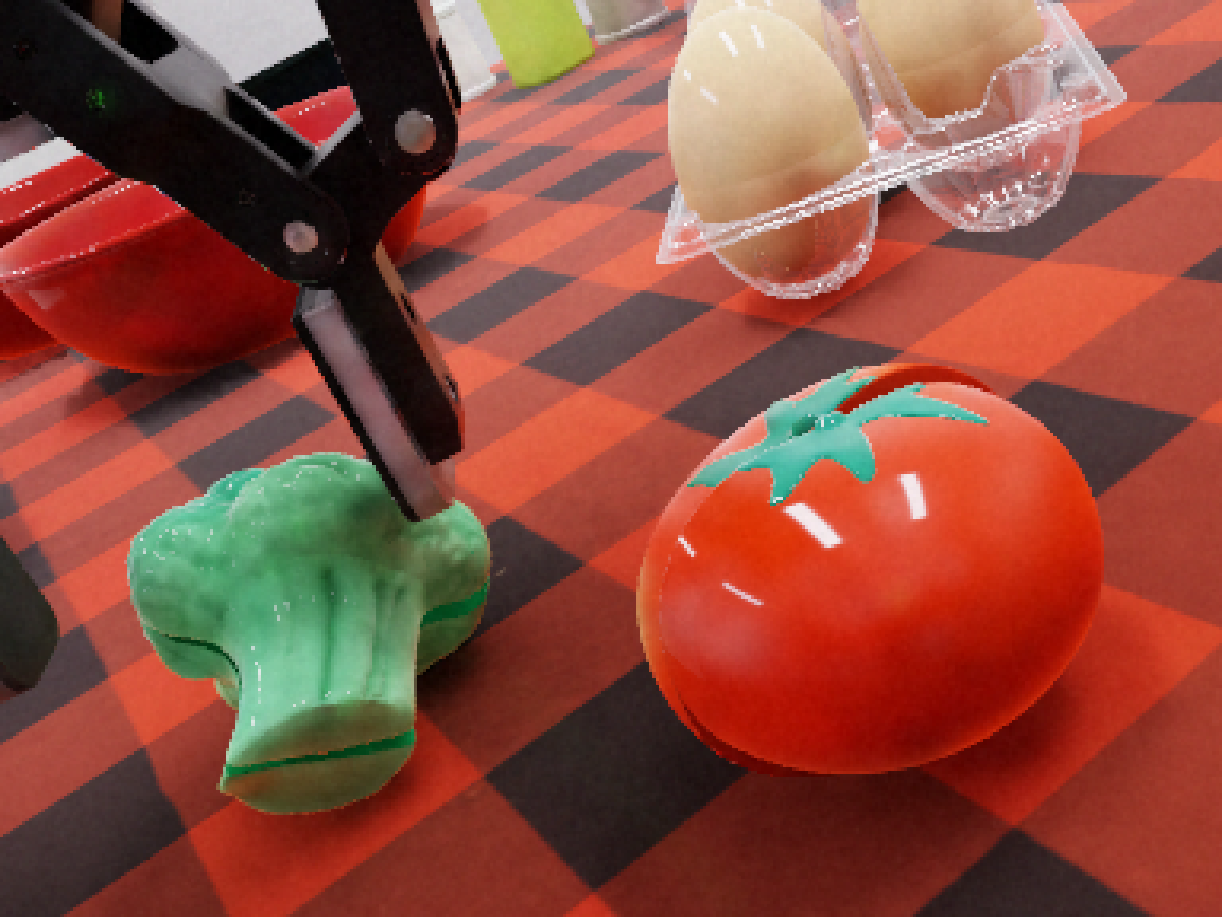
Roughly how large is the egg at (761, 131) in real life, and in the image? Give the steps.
Real size ≈ 4.5 cm
Edge pixels: (714, 12), (790, 203)
Size in pixels = sqrt((790 - 714)^2 + (203 - 12)^2) = 206 px
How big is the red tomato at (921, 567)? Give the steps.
Real size ≈ 5.4 cm
Edge pixels: (678, 689), (1088, 484)
Size in pixels = sqrt((1088 - 678)^2 + (689 - 484)^2) = 458 px
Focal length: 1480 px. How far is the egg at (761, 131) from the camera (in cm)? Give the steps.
Depth = focal length * real size / size in pixels = 1480 * 4.5 / 206 = 32.3 cm
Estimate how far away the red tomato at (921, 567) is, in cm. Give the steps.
Depth = focal length * real size / size in pixels = 1480 * 5.4 / 458 = 17.4 cm
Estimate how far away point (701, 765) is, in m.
0.207
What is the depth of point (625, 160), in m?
0.544
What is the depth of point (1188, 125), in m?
0.359
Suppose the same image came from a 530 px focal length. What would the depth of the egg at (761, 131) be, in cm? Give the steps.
Depth = focal length * real size / size in pixels = 530 * 4.5 / 206 = 11.6 cm
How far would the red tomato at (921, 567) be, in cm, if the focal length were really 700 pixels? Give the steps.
Depth = focal length * real size / size in pixels = 700 * 5.4 / 458 = 8.3 cm
